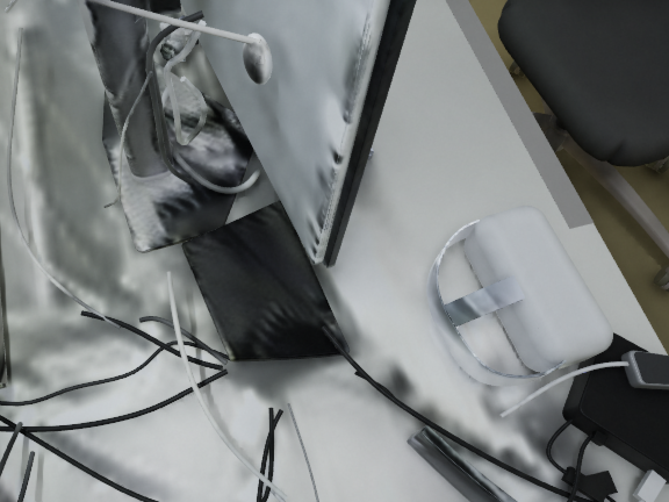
Verify: width of the headset > 20 cm?
a) No
b) Yes
Answer: a
Between the headset located at (562, 302) and the small computer located at (652, 443), how far is it?
a) 16.5 cm
b) 33.7 cm
c) 141.1 cm
d) 69.0 cm
Answer: a
How far off is the small computer located at (652, 443) from whoever took this picture?
a) 60.1 cm
b) 230.5 cm
c) 117.7 cm
Answer: a
